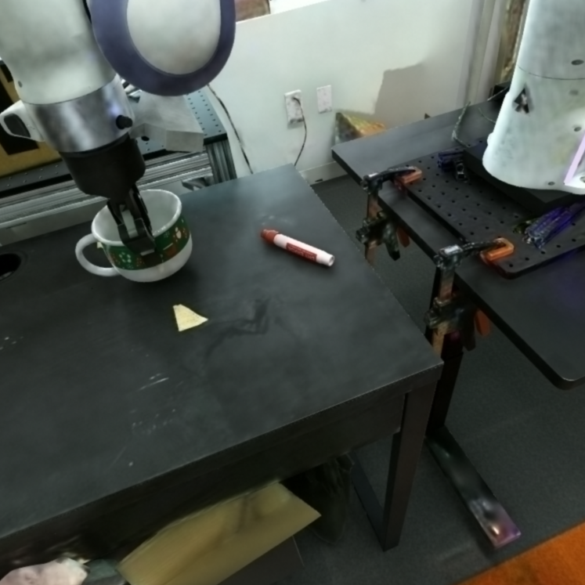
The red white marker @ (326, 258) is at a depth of 0.597 m.
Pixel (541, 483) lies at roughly 1.077 m from the camera.
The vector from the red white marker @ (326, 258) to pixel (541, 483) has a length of 0.910 m.
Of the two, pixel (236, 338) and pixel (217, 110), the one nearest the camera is pixel (236, 338).
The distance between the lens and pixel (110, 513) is 0.448 m.
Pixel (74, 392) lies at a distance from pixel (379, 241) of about 0.543 m.
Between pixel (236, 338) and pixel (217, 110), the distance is 1.456 m.
